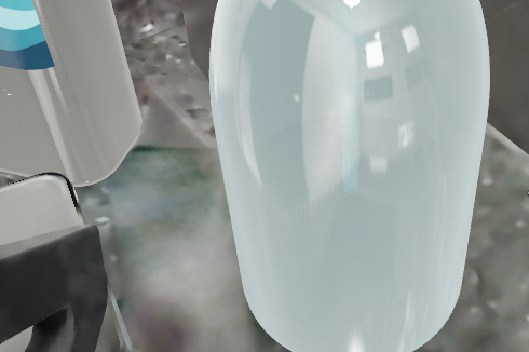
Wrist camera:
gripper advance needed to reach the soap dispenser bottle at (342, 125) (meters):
0.060
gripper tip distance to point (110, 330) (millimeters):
75
